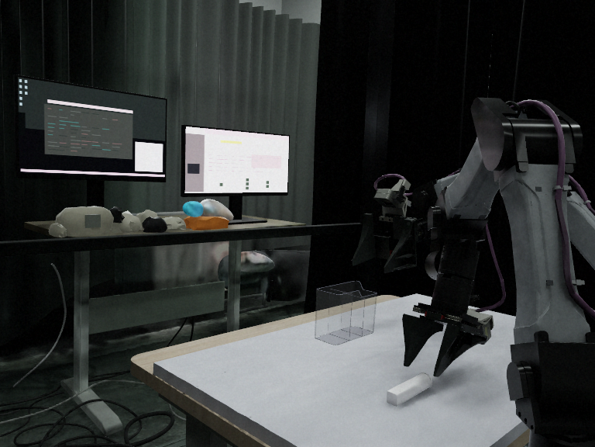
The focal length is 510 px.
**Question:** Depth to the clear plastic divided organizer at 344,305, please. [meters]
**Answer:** That's 0.968 m.

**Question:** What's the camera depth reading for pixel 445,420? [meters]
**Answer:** Close to 0.692 m.

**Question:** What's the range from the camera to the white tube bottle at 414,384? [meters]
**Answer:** I'd say 0.755 m.

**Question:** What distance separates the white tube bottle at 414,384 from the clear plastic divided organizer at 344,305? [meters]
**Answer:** I'd say 0.244 m.

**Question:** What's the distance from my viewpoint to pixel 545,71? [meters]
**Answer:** Roughly 1.747 m.

